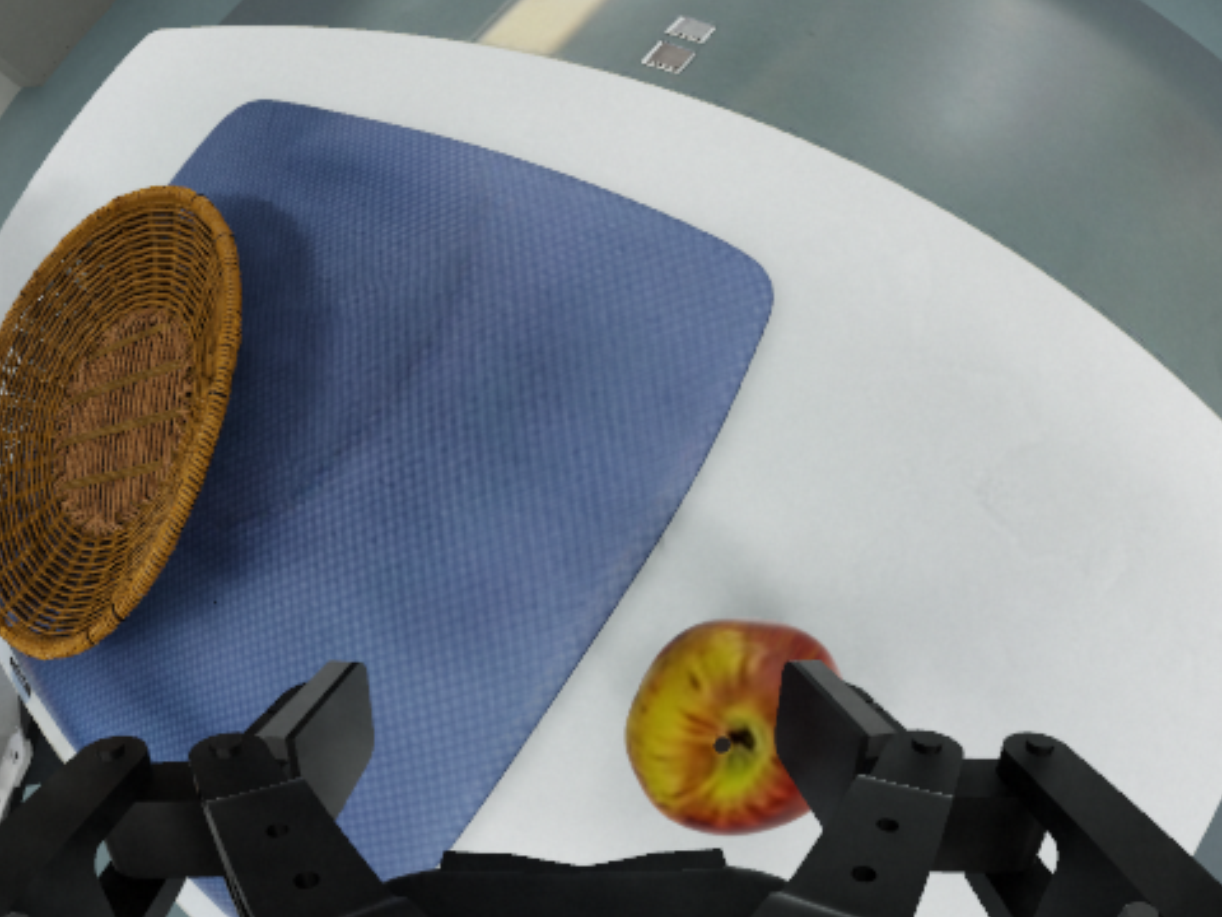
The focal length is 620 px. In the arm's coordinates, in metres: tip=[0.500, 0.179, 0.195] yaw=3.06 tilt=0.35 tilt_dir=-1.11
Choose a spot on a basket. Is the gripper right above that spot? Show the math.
Basket: pixel (118, 472)
Where the gripper would land: (626, 658)
Error right in the picture ≈ -0.294 m
Error up in the picture ≈ 0.095 m
Picture right, in the arm's axes = (cos(yaw), sin(yaw)) = (cos(3.06), sin(3.06)) = (-0.997, 0.082)
Picture up, in the arm's axes = (-sin(yaw), cos(yaw)) = (-0.082, -0.997)
Move = error right × picture right + error up × picture up = -0.294 × (-0.997, 0.082) + 0.095 × (-0.082, -0.997) = (0.285, -0.119) m
New position = tip + move = (0.500, 0.179) + (0.285, -0.119) = (0.785, 0.060) m
Distance to move = √(0.285² + (-0.119)²) = 0.309 m
Lined up (within 0.02 m)? 0.309 ≥ 0.02, so no
